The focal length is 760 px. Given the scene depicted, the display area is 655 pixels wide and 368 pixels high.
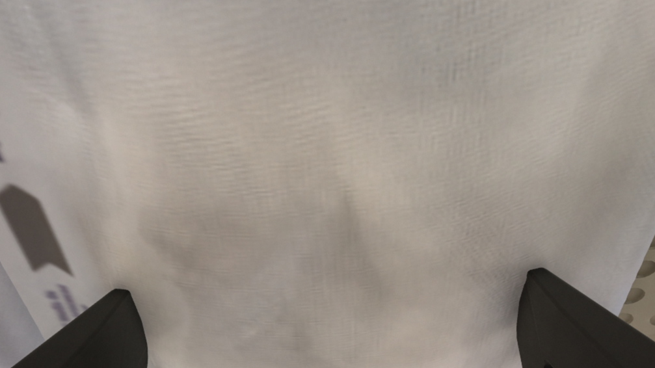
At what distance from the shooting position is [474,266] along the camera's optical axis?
107 millimetres

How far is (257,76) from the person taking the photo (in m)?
0.083

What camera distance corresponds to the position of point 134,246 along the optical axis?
0.103 meters

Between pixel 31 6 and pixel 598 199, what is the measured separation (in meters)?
0.076

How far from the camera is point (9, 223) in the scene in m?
0.108

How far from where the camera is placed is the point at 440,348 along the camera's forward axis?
0.121 metres

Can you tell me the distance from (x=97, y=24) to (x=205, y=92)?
1.3cm

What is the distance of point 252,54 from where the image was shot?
0.267ft

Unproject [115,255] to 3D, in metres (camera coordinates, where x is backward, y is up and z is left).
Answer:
(-0.107, -0.010, 0.030)

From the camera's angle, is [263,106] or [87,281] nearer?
[263,106]

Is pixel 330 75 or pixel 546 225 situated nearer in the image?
pixel 330 75

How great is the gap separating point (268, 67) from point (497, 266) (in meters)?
0.047

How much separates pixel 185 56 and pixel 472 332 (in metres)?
0.066

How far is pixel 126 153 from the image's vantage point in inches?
3.58

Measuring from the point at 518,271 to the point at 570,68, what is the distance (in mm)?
36

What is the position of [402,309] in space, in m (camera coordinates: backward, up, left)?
(-0.111, -0.018, -0.011)

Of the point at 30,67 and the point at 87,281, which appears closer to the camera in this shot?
the point at 30,67

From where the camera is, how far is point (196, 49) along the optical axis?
81 millimetres

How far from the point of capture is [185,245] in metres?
0.101

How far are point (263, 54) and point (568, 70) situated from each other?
0.113ft

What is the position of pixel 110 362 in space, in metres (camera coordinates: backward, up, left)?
(-0.102, -0.024, 0.029)
